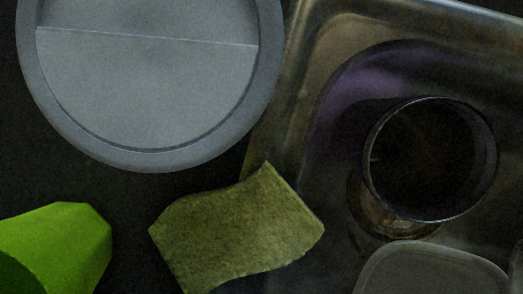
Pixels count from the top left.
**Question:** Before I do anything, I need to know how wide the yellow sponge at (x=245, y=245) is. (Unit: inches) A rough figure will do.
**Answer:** Roughly 3 inches.

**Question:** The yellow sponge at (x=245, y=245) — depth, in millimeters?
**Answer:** Approximately 292 millimeters.

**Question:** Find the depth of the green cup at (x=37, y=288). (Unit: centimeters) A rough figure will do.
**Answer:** Looks like 30 centimeters.

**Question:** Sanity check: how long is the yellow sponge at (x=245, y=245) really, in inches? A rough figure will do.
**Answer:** Around 4 inches long.

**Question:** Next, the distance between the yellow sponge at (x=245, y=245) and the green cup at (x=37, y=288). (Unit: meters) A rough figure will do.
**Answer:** I get 0.15 meters.

